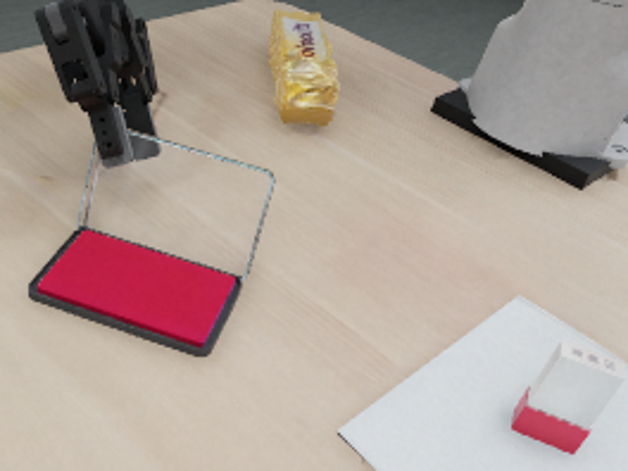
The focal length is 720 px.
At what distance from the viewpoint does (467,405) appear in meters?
0.461

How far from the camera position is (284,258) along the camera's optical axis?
21.46 inches

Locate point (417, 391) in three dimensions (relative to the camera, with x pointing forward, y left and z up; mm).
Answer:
(461, -61, -98)

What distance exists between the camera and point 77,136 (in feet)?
2.035

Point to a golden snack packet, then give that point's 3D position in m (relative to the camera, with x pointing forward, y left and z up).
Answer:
(305, 70), at (0.713, 0.012, 0.158)

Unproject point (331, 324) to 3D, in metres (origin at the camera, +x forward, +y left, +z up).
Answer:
(0.497, -0.010, -0.061)

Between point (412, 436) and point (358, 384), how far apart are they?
0.047 metres

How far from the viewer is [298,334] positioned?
482 mm

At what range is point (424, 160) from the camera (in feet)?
2.342

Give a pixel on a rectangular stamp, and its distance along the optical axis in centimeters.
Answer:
(560, 405), 43.5 centimeters

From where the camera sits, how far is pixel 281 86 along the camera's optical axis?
71.7 centimetres

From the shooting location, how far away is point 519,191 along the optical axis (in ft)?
2.304

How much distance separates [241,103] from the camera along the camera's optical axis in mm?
734

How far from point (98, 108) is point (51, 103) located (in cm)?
23.3
